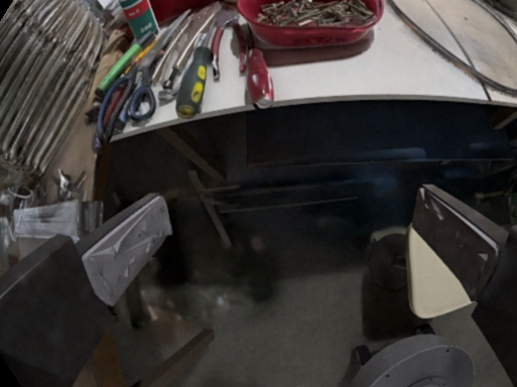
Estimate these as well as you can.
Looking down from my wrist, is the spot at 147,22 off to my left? Yep.
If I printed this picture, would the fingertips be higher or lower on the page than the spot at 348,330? Higher.
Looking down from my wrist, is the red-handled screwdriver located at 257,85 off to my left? Yep.
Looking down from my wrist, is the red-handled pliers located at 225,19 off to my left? Yep.
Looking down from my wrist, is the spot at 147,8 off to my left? Yep.
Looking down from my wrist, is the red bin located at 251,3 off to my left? Yep.
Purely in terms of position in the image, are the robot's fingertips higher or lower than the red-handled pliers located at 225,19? Lower.
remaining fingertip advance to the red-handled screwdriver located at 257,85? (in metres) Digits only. 0.193
